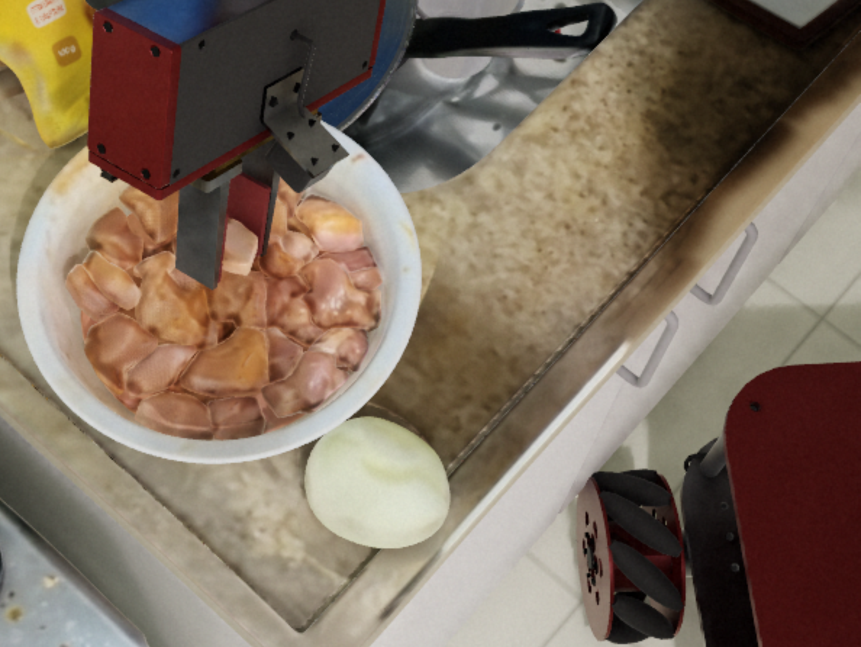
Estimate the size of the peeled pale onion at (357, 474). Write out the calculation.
Real size ≈ 7.6 cm
Endpoints: (311, 451), (444, 518)
Size in the image = √((444 − 311)² + (518 − 451)²) = 149 px
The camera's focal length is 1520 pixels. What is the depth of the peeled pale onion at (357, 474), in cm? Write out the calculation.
Distance = focal length × real size ÷ size in the image = 1520 × 7.6 ÷ 149 = 77.5 cm
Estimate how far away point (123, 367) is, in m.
0.789
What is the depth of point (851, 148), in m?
1.476
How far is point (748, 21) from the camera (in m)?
0.924
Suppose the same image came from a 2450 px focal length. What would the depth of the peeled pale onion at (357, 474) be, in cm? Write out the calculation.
Distance = focal length × real size ÷ size in the image = 2450 × 7.6 ÷ 149 = 125.0 cm
